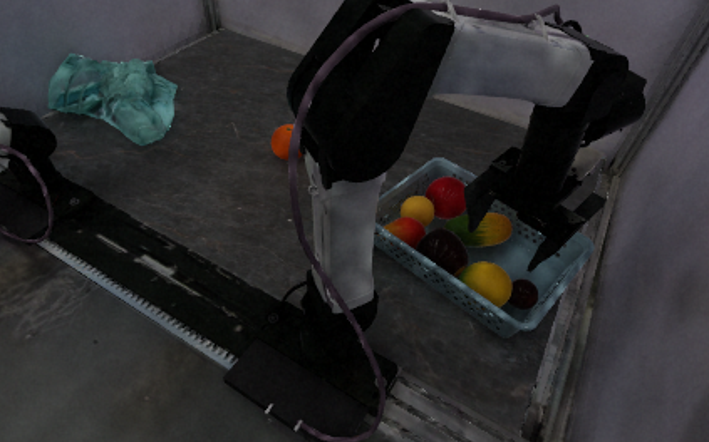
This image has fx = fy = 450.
**Is the turquoise cloth near column 114, row 101 farther from the camera than point column 37, row 360, or is it the other way around?
a. the turquoise cloth near column 114, row 101
b. point column 37, row 360**
a

**Which lies at the greater depth: point column 133, row 190 or point column 170, row 407?
a. point column 133, row 190
b. point column 170, row 407**
a

**how far the turquoise cloth near column 114, row 101 from point column 133, row 190
a. 52.0 centimetres
b. 26.9 centimetres**
b

**Give an estimate of the distance between point column 170, row 407 and point column 349, row 119.
a. 414.0 centimetres
b. 200.1 centimetres
c. 46.8 centimetres
d. 96.7 centimetres**
c

**Which is closest to the camera between point column 91, row 246 and point column 349, row 119?
a. point column 349, row 119
b. point column 91, row 246**
a

